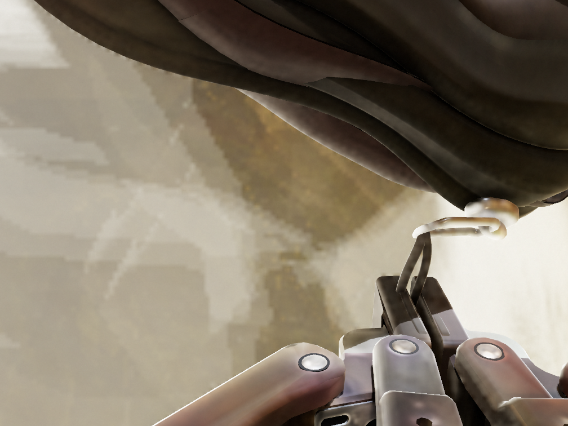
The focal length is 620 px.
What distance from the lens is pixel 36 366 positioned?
0.162 m

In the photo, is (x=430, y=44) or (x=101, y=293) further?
(x=101, y=293)

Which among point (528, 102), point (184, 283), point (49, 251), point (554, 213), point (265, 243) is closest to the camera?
point (528, 102)

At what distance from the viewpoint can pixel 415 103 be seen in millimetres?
118

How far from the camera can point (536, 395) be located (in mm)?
107

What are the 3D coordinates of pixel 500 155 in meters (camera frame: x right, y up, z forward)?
(0.048, 0.013, 0.136)

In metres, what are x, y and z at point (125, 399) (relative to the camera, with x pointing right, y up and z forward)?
(-0.044, -0.052, 0.173)

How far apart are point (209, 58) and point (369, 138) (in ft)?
0.163

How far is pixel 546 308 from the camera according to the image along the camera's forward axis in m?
0.332

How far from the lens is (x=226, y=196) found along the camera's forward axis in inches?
8.96

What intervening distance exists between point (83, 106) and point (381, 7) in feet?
0.427

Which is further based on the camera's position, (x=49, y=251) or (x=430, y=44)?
(x=49, y=251)

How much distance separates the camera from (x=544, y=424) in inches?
3.65

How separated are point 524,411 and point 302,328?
131 millimetres

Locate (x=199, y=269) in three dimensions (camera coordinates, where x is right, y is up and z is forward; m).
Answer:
(-0.028, -0.019, 0.207)

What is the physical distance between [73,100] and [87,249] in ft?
0.176

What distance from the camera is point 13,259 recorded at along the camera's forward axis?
0.170 meters

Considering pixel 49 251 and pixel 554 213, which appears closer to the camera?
pixel 49 251

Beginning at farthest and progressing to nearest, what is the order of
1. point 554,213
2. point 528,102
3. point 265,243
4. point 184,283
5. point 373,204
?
1. point 554,213
2. point 373,204
3. point 265,243
4. point 184,283
5. point 528,102

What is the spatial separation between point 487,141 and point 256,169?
124 mm

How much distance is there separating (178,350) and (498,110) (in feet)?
0.383

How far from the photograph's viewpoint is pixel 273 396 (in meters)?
0.105

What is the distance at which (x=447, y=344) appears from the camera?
13.0cm
